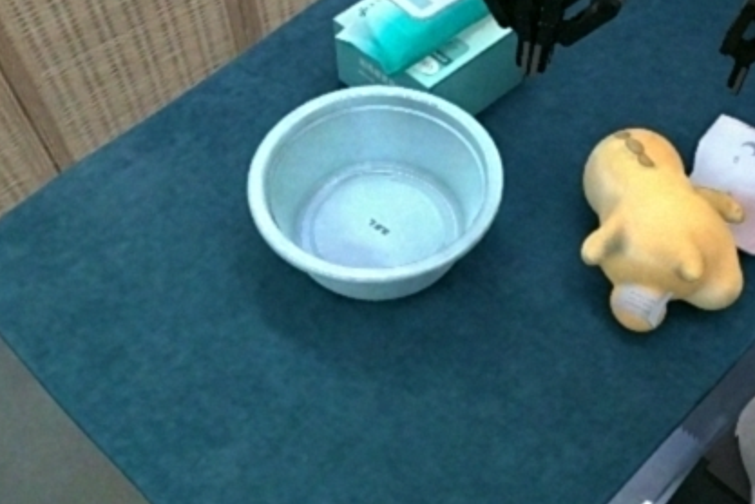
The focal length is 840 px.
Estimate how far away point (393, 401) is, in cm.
82.0
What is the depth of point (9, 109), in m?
1.595
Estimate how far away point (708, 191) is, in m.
0.827
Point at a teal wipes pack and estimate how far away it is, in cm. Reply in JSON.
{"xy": [453, 2], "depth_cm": 91.9}
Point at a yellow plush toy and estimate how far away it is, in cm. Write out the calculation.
Pixel: (643, 229)
Edge pixels: (661, 320), (665, 139)
Size in pixels = √((665 - 661)² + (320 - 139)²) = 181 px
Real size ≈ 18.4 cm
Distance = focal length × real size / size in pixels = 840 × 18.4 / 181 = 85.4 cm
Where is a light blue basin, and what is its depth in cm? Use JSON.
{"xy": [368, 153], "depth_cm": 96.3}
